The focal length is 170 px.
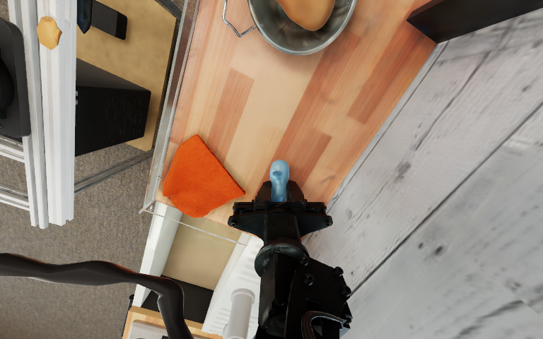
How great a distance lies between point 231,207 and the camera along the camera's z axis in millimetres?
272

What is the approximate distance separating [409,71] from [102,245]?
1.535 metres

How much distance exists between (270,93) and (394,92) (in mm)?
148

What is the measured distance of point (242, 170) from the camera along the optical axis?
24.7 cm

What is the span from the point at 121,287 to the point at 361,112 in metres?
1.717

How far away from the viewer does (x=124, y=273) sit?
6.0 cm

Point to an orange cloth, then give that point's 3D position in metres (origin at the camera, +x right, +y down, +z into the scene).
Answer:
(190,185), at (-0.117, 0.023, 0.250)

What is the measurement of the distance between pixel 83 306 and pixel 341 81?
2.105 meters

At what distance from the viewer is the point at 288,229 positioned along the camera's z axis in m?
0.139

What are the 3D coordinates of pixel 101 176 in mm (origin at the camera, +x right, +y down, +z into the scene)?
(-410, 18, 415)

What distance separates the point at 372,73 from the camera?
7.81 inches

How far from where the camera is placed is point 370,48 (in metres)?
0.189

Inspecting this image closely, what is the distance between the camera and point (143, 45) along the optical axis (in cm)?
49.4

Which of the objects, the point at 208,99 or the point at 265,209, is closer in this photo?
the point at 265,209

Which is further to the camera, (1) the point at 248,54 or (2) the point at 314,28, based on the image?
(1) the point at 248,54

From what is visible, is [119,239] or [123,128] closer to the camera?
[123,128]

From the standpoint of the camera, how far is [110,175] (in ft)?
1.468

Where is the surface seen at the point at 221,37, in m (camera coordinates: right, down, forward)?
(-0.054, -0.144, 0.188)
